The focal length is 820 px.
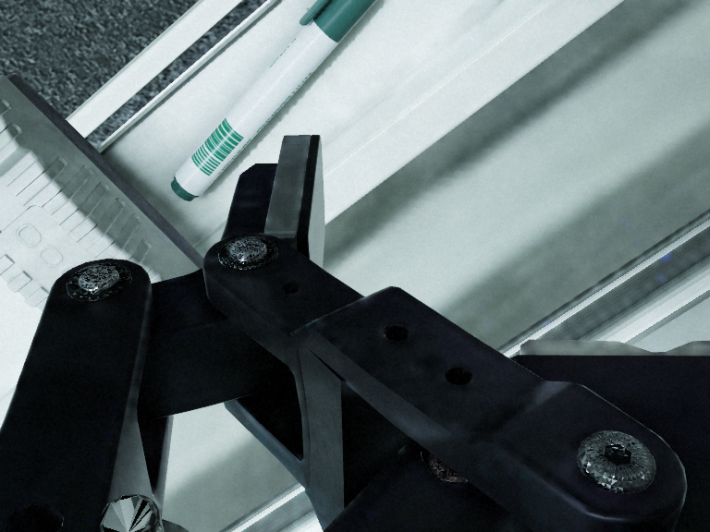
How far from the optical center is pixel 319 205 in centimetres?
14.0

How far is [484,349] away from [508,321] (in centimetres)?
62.4

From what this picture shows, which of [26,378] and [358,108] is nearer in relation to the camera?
[26,378]

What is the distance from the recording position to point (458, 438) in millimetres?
74

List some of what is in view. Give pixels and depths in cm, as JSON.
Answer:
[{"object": "green marker", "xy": [209, 151], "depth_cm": 39.9}]

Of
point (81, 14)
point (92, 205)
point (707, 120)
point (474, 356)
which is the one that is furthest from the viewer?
point (81, 14)

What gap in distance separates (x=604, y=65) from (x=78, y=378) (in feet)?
2.729

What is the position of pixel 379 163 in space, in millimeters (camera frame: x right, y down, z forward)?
(12, -50, 402)

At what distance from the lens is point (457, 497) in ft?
0.252

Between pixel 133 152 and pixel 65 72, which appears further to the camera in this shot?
pixel 65 72

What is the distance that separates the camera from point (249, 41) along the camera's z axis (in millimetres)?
385

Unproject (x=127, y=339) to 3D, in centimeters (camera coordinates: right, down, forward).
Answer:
(-2.6, 0.8, 9.5)

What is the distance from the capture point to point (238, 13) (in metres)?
1.035

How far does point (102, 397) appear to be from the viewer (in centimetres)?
8.7

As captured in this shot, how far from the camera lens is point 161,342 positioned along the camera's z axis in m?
0.105

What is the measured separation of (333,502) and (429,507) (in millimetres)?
27

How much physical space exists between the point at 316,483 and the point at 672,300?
0.128 meters

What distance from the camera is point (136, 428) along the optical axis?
93 mm
